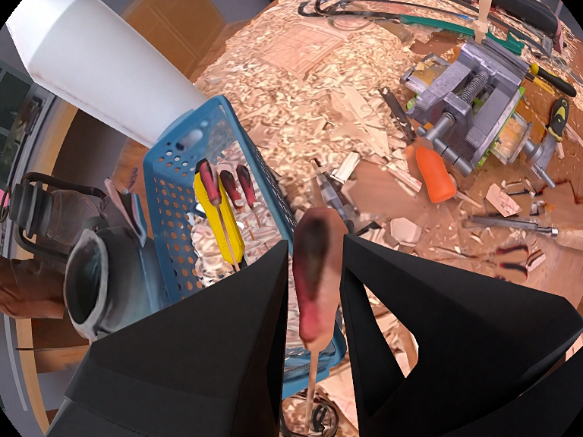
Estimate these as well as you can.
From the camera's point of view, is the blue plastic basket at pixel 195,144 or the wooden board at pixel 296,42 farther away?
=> The wooden board.
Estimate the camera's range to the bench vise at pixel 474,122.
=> About 6.3in.
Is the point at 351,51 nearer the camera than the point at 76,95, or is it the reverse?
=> The point at 76,95.
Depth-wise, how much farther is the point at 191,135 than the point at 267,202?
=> About 3.1in.
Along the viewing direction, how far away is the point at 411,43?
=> About 11.6in.
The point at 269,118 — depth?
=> About 13.4in.
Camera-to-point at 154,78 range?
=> About 7.8in.
